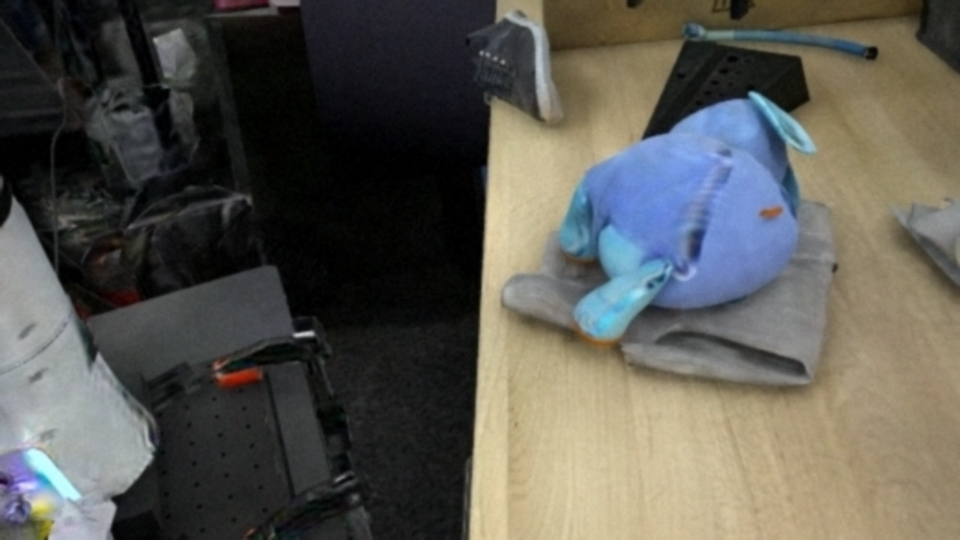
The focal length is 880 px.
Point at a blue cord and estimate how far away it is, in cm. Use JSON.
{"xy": [699, 32], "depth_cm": 107.5}
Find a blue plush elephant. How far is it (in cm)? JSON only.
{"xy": [702, 237], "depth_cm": 56.0}
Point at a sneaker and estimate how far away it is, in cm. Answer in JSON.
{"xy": [524, 42], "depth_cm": 95.3}
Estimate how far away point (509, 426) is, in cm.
60.4
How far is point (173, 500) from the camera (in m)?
0.728
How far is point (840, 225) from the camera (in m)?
0.746
